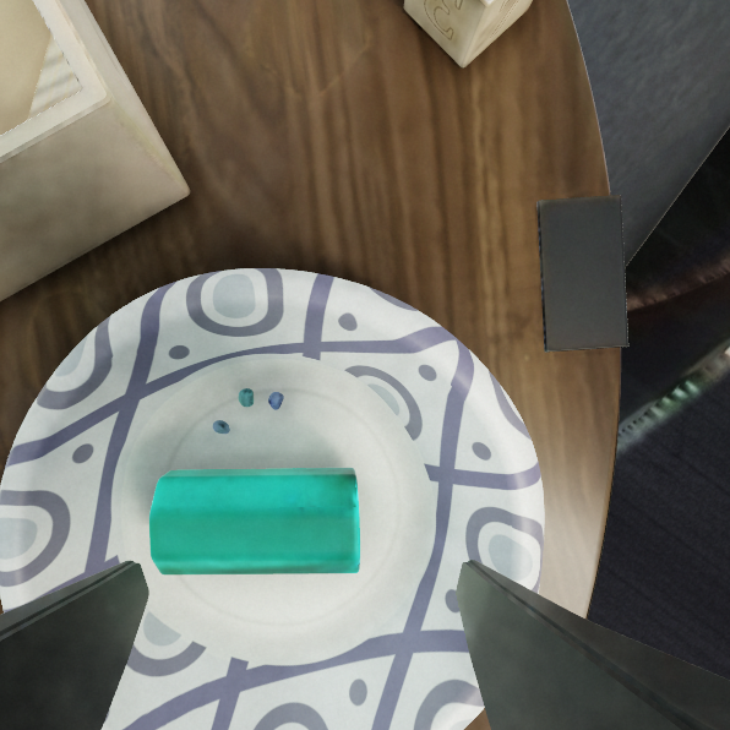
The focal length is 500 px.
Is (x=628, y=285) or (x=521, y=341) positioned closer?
(x=521, y=341)

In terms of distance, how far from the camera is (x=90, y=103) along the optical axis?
10.2cm

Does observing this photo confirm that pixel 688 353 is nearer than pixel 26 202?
No

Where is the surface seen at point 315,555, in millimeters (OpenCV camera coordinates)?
(-14, 53, 138)

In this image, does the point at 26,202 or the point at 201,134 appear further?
the point at 201,134

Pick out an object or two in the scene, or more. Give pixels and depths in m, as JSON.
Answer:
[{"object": "green cylinder block", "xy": [288, 523], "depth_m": 0.137}, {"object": "wooden number blocks", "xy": [457, 28], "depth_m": 0.156}]

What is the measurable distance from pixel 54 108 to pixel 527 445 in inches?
5.42

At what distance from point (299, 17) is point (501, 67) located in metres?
0.070

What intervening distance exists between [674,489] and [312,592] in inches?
53.30

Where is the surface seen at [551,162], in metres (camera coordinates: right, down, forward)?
(0.062, -0.068, 0.173)

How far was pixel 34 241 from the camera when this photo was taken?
13.7 centimetres

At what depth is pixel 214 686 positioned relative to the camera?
15.1cm

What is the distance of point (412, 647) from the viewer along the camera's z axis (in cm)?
15.2

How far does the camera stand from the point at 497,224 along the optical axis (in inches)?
6.76

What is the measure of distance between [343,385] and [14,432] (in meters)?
0.113

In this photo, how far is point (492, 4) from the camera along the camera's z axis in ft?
0.467

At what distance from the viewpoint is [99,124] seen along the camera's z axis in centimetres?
10.7

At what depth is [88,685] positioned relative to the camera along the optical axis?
0.263 ft
